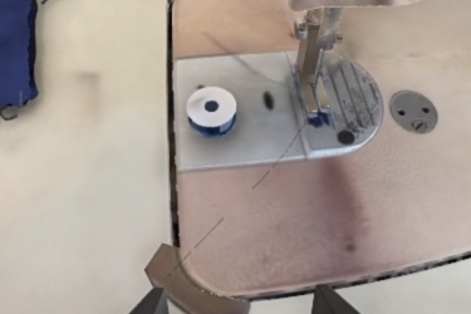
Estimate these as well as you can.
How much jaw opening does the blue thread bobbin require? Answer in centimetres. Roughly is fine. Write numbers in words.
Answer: two centimetres
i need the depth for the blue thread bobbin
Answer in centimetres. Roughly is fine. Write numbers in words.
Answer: seventeen centimetres
